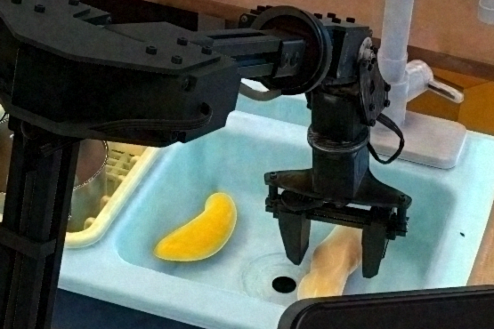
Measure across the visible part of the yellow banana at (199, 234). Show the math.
True size ≈ 2.9 cm
Endpoints: (189, 222), (216, 252)
Size in pixels = √((216 - 189)² + (252 - 222)²) = 40 px
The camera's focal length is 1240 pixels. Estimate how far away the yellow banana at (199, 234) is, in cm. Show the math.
Depth = focal length × true size / size in pixels = 1240 × 2.9 / 40 = 89.9 cm
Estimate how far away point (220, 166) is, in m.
0.94
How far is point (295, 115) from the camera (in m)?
0.96
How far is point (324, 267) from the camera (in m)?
0.85
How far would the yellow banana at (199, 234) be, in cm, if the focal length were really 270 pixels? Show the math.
Depth = focal length × true size / size in pixels = 270 × 2.9 / 40 = 19.6 cm
